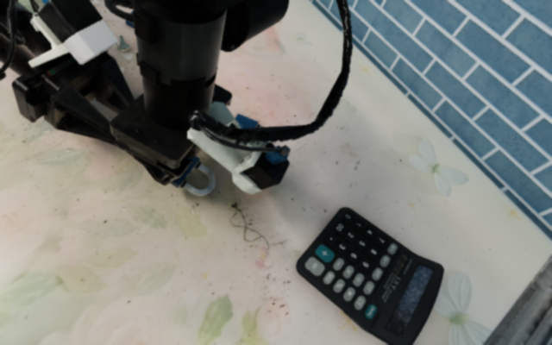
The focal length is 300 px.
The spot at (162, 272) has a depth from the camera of 33.3 cm.
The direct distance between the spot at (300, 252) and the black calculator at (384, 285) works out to 10.5 cm.
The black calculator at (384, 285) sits 35.9 cm from the camera.
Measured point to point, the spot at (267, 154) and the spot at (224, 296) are 17.2 cm apart.
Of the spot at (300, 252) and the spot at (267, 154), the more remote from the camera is the spot at (300, 252).
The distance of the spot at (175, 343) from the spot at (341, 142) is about 36.4 cm.
